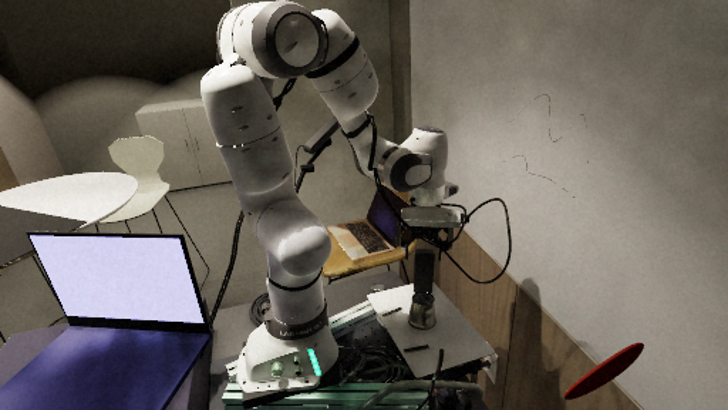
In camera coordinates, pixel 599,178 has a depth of 0.874 m.
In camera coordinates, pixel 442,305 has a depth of 1.055 m.
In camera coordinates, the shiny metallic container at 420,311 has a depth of 0.959 m.
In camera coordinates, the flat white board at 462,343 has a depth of 0.929 m.
